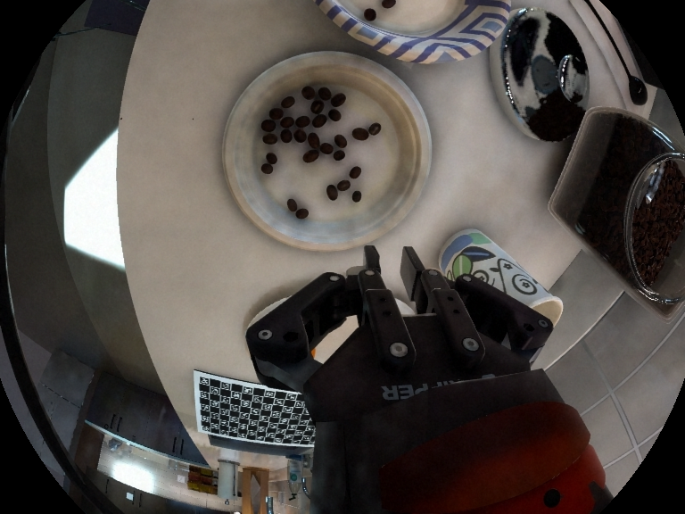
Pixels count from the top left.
(1) What's the camera depth reading for the silver lid at pixel [542, 91] (centimetres)? Use a full sentence.
Solution: Seen from the camera, the silver lid at pixel [542, 91] lies at a depth of 12.6cm.
(2) Estimate depth: point [426, 88]. Use centimetres. Use a full sentence.
Solution: The camera depth at point [426, 88] is 14.9cm.
(3) What's the 3D distance the small white plate at pixel [376, 88] to the silver lid at pixel [542, 91] (centimetres)? Use a full sentence.
Solution: The vector from the small white plate at pixel [376, 88] to the silver lid at pixel [542, 91] has a length of 14.4cm.
(4) Tell me the distance between the camera and the small white plate at pixel [376, 88]. Use centimetres. Use a full sentence.
Solution: Along the camera's viewing axis, the small white plate at pixel [376, 88] is 14.0cm out.
